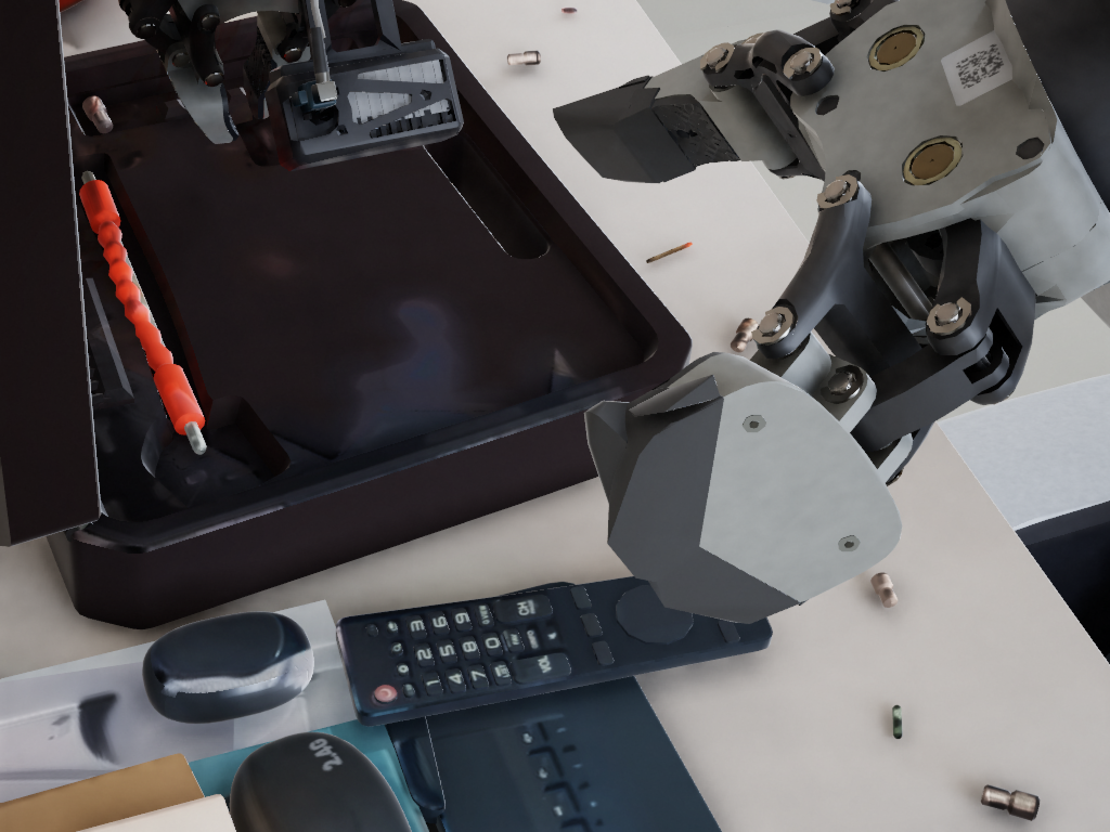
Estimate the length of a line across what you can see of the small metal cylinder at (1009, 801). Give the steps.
True span ≈ 2.1 cm
Endpoints: (982, 794), (1038, 809)
Span in pixels = √((1038 - 982)² + (809 - 794)²) = 58 px
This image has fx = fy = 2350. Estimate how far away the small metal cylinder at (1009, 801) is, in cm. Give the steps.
Depth = focal length · true span / span in pixels = 2350 · 2.1 / 58 = 85.1 cm
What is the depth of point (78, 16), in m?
1.18
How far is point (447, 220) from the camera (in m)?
1.03
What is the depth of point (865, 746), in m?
0.88
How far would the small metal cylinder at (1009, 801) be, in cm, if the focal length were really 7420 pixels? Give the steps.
Depth = focal length · true span / span in pixels = 7420 · 2.1 / 58 = 268.7 cm
